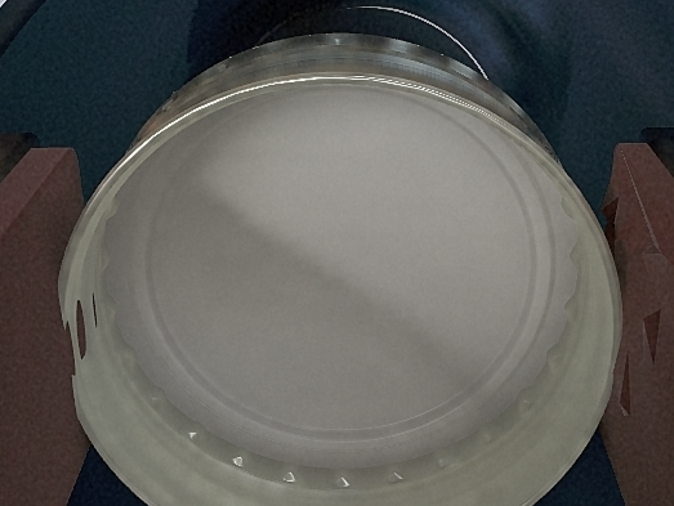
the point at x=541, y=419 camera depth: 8.1 centimetres
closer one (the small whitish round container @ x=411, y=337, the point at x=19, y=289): the point at x=19, y=289
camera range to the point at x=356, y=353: 8.5 centimetres
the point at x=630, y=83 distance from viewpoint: 11.8 centimetres
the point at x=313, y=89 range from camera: 7.6 centimetres
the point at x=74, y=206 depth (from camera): 7.3 centimetres
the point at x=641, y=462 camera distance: 6.6 centimetres
